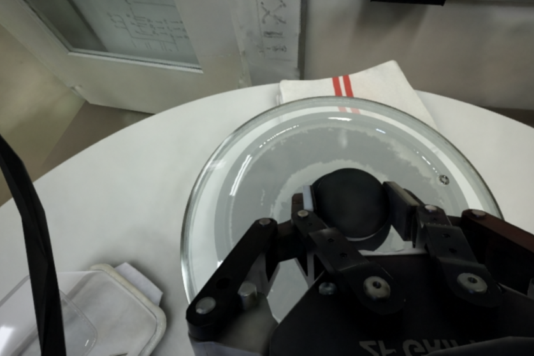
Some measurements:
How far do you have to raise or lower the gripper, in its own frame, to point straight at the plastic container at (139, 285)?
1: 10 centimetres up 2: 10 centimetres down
2
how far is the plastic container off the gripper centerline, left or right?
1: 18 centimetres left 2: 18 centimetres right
1
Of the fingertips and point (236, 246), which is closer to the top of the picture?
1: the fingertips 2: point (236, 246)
1
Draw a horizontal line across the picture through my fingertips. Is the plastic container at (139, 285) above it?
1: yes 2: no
2
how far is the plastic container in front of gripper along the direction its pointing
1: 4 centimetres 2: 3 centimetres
2
